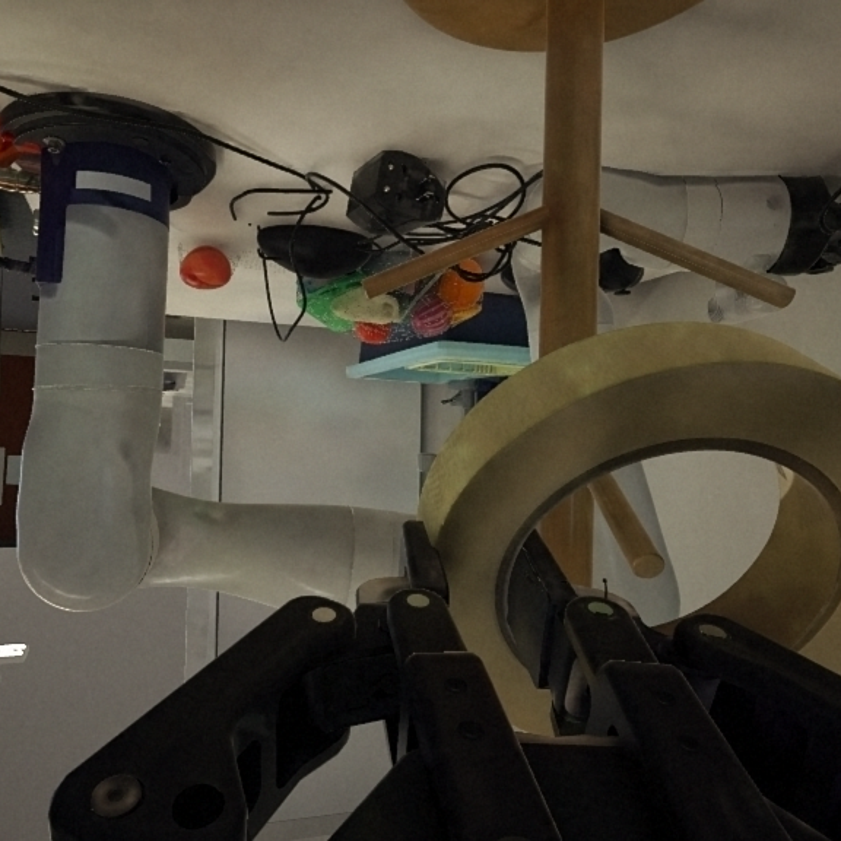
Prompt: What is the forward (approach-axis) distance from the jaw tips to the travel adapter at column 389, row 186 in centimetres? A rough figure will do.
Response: 38 cm

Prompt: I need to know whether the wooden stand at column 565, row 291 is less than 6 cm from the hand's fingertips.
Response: Nope

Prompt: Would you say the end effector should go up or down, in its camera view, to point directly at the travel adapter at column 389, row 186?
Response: Up

